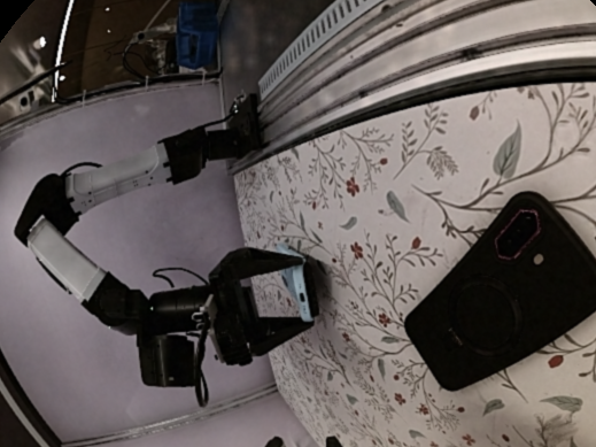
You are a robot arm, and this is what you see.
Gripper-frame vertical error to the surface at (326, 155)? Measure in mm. Up: 151 mm
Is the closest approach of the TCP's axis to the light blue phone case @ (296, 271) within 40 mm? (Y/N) Y
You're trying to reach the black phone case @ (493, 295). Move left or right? Right
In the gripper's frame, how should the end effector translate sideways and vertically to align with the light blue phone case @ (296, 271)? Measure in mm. Left: 14 mm, then up: 25 mm
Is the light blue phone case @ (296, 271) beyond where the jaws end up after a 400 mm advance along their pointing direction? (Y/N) N
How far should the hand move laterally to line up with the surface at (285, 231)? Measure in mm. Left: 39 mm
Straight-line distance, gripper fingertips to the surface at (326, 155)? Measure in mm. 255 mm
